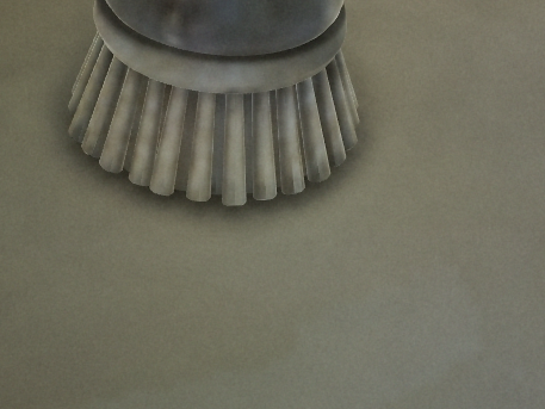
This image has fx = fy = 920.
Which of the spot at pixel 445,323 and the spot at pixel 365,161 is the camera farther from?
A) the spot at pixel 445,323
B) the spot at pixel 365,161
B
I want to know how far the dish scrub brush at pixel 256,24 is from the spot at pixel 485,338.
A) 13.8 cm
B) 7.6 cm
B
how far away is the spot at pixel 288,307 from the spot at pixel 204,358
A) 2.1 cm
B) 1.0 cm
A
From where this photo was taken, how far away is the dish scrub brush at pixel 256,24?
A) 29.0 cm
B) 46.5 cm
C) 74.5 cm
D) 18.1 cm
D
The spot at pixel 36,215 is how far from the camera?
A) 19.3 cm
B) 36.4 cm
A
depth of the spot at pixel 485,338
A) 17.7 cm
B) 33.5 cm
A
